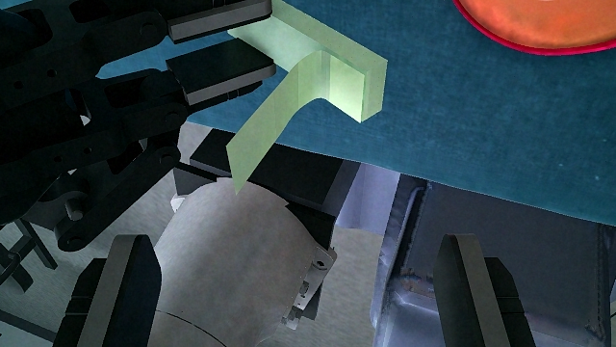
Compute the lateral displacement of point (262, 337) from the center of the fingertips. [cm] A rough figure will do. Reply in plain English.
About 4 centimetres left.
What is the separation between the fingertips and point (134, 195), in cm? A rough figure will do. Reply in plain English.
Distance is 9 centimetres.
How far from the tips of my gripper is point (219, 44), in cm? A rough figure will do. Reply in plain English.
Distance is 10 centimetres.
Point (262, 337) is how far from the camera, in cm? A rough figure will do. Reply in plain English.
I'd say 47 centimetres.
